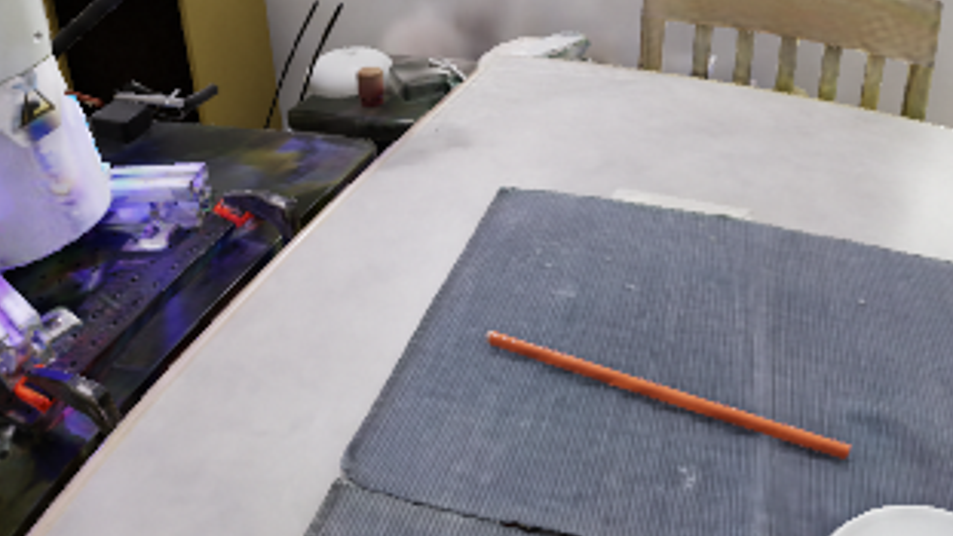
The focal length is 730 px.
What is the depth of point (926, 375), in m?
0.433
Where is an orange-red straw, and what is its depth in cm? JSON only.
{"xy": [660, 390], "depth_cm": 41.4}
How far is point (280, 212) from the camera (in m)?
0.571
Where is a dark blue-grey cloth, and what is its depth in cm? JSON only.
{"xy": [571, 448], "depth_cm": 38.8}
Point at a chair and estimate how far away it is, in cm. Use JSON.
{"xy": [874, 13], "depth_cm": 83.5}
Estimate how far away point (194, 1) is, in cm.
162.0
